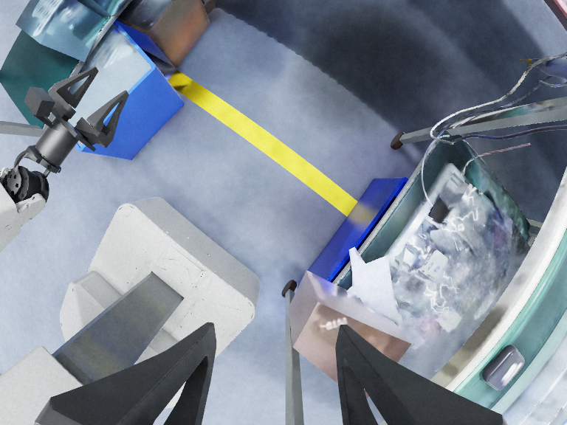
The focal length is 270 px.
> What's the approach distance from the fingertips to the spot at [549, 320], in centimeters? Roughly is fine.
4 cm
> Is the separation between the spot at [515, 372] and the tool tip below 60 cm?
yes
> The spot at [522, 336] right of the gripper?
yes
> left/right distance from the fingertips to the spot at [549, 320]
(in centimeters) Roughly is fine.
28 cm to the right
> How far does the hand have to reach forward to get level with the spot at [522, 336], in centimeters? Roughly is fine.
4 cm
